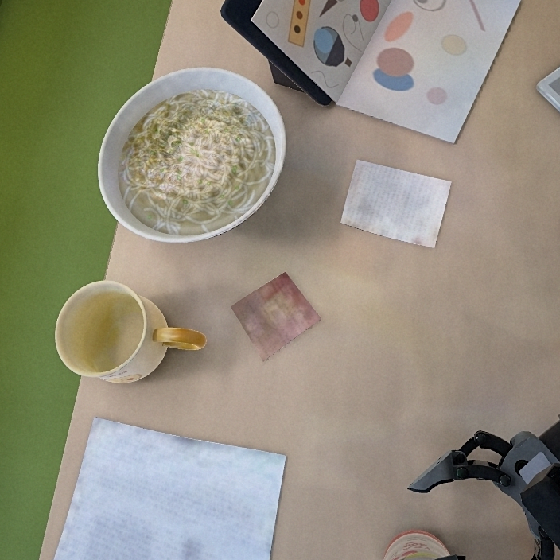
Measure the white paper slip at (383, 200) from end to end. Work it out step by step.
Real size ≈ 11.0 cm
Opposite edges: (347, 191), (443, 215)
Size in pixels = √((443 − 347)² + (215 − 191)²) = 99 px
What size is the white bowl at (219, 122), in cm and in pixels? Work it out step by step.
Real size ≈ 20.3 cm
Opposite edges: (99, 155), (285, 155)
Size in pixels = 285 − 99 = 186 px
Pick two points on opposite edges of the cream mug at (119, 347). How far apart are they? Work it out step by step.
Real size ≈ 9.2 cm
Opposite edges: (100, 378), (150, 300)
Size in pixels = √((150 − 100)² + (378 − 300)²) = 93 px
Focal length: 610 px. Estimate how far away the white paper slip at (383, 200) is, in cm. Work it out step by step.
Depth = focal length × real size ÷ size in pixels = 610 × 11.0 ÷ 99 = 67.8 cm
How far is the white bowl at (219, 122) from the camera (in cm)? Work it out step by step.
Depth = focal length × real size ÷ size in pixels = 610 × 20.3 ÷ 186 = 66.6 cm
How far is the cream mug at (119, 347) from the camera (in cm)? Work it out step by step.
Depth = focal length × real size ÷ size in pixels = 610 × 9.2 ÷ 93 = 60.3 cm
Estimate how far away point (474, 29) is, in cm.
75.0
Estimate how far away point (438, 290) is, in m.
0.641
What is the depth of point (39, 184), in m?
1.103
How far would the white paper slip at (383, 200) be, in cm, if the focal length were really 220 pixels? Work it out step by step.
Depth = focal length × real size ÷ size in pixels = 220 × 11.0 ÷ 99 = 24.4 cm
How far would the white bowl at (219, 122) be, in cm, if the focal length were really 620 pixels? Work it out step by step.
Depth = focal length × real size ÷ size in pixels = 620 × 20.3 ÷ 186 = 67.7 cm
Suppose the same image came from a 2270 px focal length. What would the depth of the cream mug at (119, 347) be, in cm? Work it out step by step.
Depth = focal length × real size ÷ size in pixels = 2270 × 9.2 ÷ 93 = 224.6 cm
